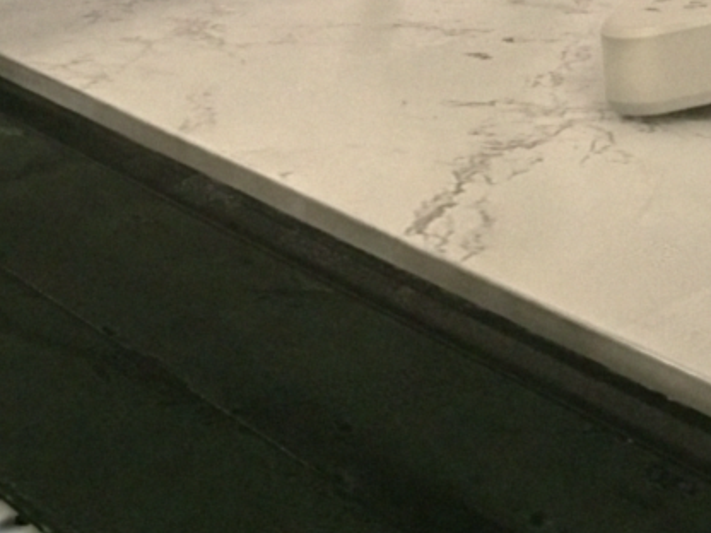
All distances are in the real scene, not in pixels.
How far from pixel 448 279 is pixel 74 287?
10.1 cm

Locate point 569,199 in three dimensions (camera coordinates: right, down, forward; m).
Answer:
(0.063, -0.020, 0.454)

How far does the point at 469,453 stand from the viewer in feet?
1.06

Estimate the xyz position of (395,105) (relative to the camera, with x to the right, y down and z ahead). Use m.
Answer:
(0.014, -0.056, 0.523)

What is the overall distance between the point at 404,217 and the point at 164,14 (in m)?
0.22

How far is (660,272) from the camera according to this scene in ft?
1.35

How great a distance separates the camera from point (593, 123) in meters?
0.51

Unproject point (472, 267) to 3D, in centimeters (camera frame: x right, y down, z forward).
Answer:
(3.1, 0.0, 41.0)

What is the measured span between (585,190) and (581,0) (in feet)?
0.69

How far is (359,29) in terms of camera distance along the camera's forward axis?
1.973ft

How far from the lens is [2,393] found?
1.104ft

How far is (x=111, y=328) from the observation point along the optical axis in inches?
14.47

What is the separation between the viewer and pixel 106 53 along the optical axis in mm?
565

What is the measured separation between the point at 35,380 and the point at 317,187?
138 millimetres

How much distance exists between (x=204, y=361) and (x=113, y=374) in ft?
0.07

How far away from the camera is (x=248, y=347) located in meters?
0.36

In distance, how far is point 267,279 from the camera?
15.54 inches
